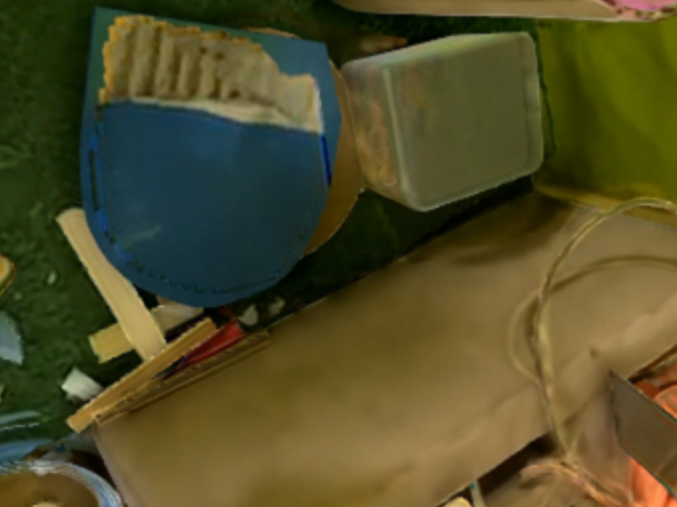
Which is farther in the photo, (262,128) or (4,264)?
(262,128)

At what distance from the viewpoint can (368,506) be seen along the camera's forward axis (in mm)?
178

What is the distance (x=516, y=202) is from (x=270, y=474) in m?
0.159

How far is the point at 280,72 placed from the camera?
23.4 cm

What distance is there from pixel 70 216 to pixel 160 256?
2.7cm

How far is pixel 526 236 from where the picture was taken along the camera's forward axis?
0.901 ft

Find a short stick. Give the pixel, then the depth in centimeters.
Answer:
(110,282), 22.6 centimeters

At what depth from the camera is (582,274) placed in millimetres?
243

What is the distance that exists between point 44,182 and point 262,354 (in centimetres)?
8.1

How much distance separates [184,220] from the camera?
9.03 inches

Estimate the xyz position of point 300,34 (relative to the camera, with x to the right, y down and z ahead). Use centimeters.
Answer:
(-1.1, -6.6, 24.0)

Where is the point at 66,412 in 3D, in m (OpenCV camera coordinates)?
(-0.081, 0.047, 0.232)

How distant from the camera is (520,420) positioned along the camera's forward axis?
0.197 m

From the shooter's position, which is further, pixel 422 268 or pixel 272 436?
pixel 422 268

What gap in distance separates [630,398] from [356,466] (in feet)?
0.260

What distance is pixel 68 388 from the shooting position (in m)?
0.229

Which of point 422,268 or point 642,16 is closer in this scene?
point 642,16

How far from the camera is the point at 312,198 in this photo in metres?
0.248
